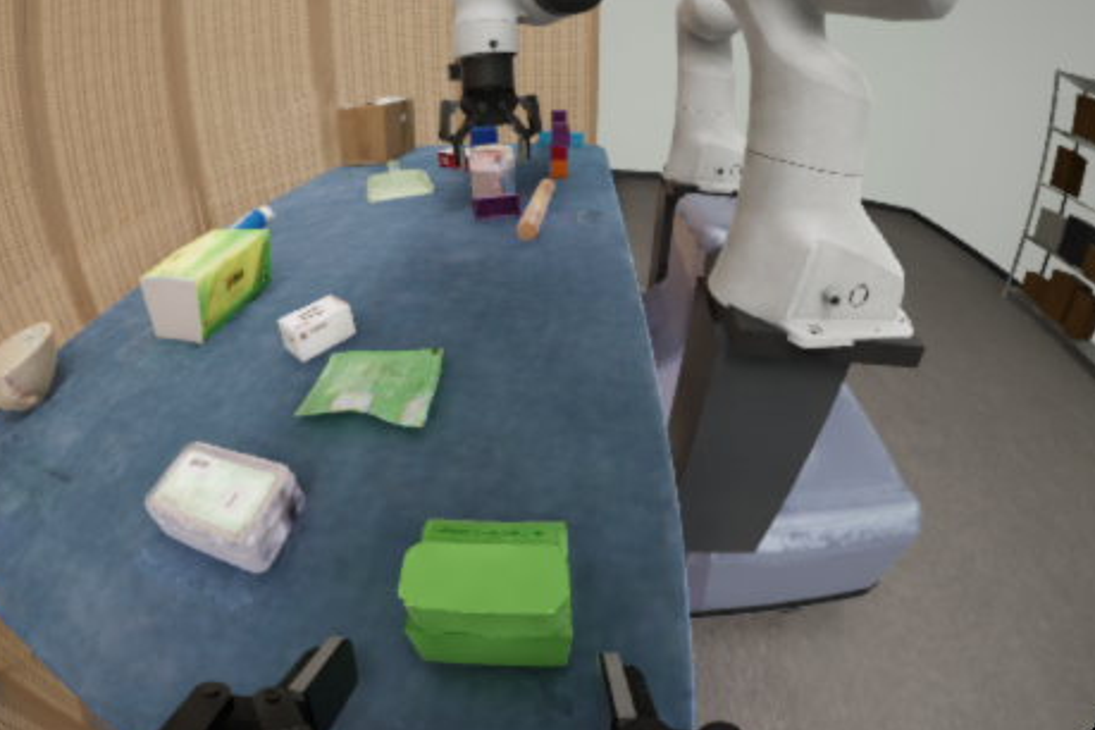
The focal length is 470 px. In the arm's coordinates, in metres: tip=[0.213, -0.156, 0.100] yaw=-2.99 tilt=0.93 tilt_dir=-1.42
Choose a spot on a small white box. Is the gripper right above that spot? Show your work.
Small white box: at (306, 337)
Going straight down, the gripper lands at: (484, 690)
Gap right in the image ~ -0.171 m
Gap up in the image ~ 0.247 m
Image right, in the arm's axes = (cos(yaw), sin(yaw)) = (cos(-2.99), sin(-2.99)) = (-0.989, -0.151)
Image up, in the arm's axes = (-sin(yaw), cos(yaw)) = (0.151, -0.989)
Move = gap right * image right + gap up * image up = -0.171 * (-0.989, -0.151) + 0.247 * (0.151, -0.989) = (0.206, -0.218) m
New position = tip + move = (0.213, -0.156) + (0.206, -0.218) = (0.419, -0.374) m
Length of the move = sqrt(0.206**2 + (-0.218)**2) = 0.300 m
Lined up (within 0.02 m)? 0.300 >= 0.02, so no
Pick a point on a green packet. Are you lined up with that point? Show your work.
Green packet: at (404, 380)
Going straight down, the gripper lands at: (484, 690)
Gap right in the image ~ -0.076 m
Gap up in the image ~ 0.212 m
Image right, in the arm's axes = (cos(yaw), sin(yaw)) = (cos(-2.99), sin(-2.99)) = (-0.989, -0.151)
Image up, in the arm's axes = (-sin(yaw), cos(yaw)) = (0.151, -0.989)
Move = gap right * image right + gap up * image up = -0.076 * (-0.989, -0.151) + 0.212 * (0.151, -0.989) = (0.107, -0.198) m
New position = tip + move = (0.213, -0.156) + (0.107, -0.198) = (0.320, -0.354) m
Length of the move = sqrt(0.107**2 + (-0.198)**2) = 0.225 m
Lined up (within 0.02 m)? 0.225 >= 0.02, so no
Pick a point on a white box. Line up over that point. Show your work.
White box: at (258, 495)
Going straight down, the gripper lands at: (484, 690)
Gap right in the image ~ -0.126 m
Gap up in the image ~ 0.078 m
Image right, in the arm's axes = (cos(yaw), sin(yaw)) = (cos(-2.99), sin(-2.99)) = (-0.989, -0.151)
Image up, in the arm's axes = (-sin(yaw), cos(yaw)) = (0.151, -0.989)
Move = gap right * image right + gap up * image up = -0.126 * (-0.989, -0.151) + 0.078 * (0.151, -0.989) = (0.136, -0.058) m
New position = tip + move = (0.213, -0.156) + (0.136, -0.058) = (0.349, -0.214) m
Length of the move = sqrt(0.136**2 + (-0.058)**2) = 0.148 m
Lined up before the move (within 0.02 m)? 0.148 >= 0.02, so no
